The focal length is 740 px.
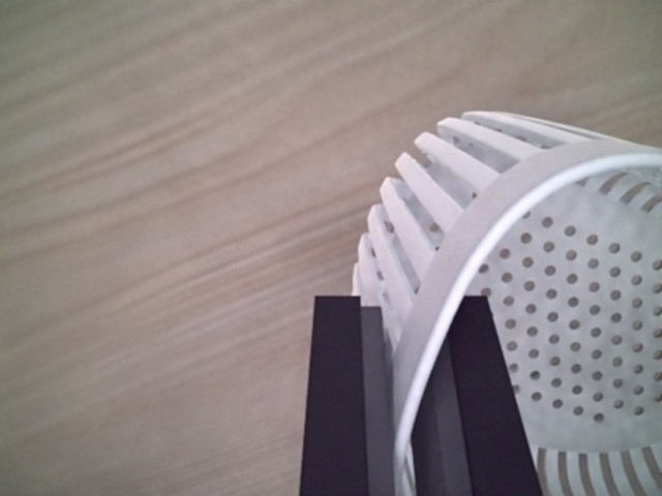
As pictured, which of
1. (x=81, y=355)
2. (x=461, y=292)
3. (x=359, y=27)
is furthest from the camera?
(x=81, y=355)

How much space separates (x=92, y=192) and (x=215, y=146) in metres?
0.04

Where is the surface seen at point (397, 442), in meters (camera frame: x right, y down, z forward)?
(0.008, 0.023, 0.089)

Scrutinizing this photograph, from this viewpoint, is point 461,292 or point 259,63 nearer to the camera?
point 461,292

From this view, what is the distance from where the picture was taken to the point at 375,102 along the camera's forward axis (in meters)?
0.24

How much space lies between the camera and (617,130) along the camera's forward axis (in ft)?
0.81

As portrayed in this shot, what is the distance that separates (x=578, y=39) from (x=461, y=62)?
3.8cm

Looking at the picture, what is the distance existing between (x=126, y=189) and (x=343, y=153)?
0.239ft

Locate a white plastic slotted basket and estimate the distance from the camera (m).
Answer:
(474, 166), 0.106 m

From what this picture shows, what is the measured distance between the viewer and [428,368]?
86 millimetres

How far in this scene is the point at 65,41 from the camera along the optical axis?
22.9 centimetres

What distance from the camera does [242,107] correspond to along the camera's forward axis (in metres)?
0.24

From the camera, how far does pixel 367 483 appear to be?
84 mm

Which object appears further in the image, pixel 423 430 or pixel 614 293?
pixel 614 293

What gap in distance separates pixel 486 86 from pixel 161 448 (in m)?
0.17

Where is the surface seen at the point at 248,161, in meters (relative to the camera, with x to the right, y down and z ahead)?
(-0.027, -0.029, 0.243)

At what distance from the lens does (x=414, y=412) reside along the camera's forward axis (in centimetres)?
8.8

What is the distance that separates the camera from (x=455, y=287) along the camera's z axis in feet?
0.28
